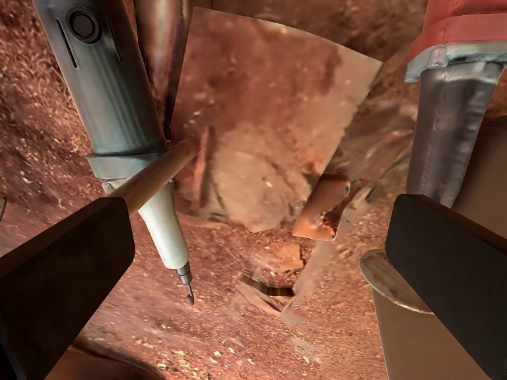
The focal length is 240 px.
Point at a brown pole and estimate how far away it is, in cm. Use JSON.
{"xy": [139, 192], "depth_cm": 15.3}
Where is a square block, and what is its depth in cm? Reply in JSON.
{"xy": [238, 91], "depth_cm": 19.9}
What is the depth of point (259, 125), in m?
0.211
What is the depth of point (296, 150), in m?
0.216
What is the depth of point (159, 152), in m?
0.206
